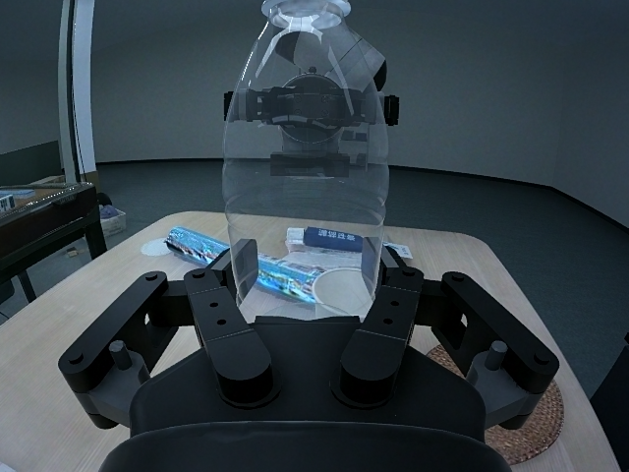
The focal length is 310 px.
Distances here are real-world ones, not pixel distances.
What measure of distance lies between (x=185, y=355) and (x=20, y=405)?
0.618 feet

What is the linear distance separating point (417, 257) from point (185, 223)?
0.461 metres

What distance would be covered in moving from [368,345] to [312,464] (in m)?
0.043

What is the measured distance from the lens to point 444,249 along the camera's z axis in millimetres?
520

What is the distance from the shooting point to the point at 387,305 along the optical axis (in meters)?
0.083

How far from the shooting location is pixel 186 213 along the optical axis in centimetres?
67.0

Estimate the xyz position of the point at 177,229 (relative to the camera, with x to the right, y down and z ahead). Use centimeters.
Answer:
(-22.0, -1.0, 46.3)

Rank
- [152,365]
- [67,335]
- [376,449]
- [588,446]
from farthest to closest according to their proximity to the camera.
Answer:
[67,335] → [588,446] → [152,365] → [376,449]

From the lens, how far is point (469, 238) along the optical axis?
0.571 m

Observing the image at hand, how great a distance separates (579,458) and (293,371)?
10.86 inches

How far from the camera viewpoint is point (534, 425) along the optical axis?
0.177m

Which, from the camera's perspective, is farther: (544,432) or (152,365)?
(544,432)

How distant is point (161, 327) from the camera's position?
0.107 metres

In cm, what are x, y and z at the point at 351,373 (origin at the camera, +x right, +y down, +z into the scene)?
(0.7, 2.7, 5.6)

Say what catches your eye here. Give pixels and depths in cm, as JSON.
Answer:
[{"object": "white round disc", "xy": [154, 251], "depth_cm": 47.9}]

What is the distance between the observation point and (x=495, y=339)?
0.075 meters

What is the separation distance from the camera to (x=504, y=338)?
7.2 cm

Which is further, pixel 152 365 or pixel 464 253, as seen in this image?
pixel 464 253
